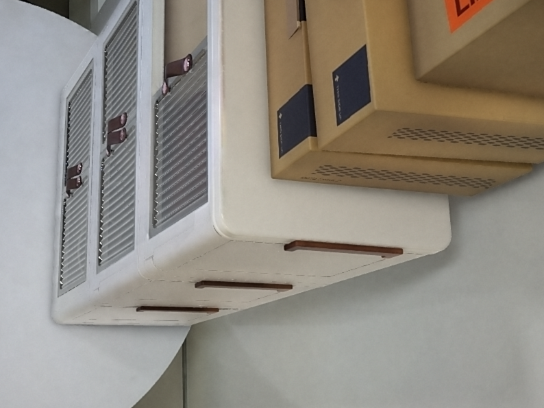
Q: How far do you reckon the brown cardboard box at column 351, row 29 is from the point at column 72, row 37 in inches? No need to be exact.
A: 43 in
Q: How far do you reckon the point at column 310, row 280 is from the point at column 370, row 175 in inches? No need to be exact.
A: 12 in
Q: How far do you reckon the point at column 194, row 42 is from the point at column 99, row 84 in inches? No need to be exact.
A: 10 in
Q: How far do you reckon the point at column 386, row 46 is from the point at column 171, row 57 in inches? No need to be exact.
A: 21 in
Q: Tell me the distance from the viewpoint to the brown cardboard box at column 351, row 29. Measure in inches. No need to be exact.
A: 27 in
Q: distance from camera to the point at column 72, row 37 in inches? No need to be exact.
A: 65 in
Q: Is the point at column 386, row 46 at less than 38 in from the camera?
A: yes
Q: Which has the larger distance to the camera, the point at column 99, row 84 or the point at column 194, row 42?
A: the point at column 99, row 84
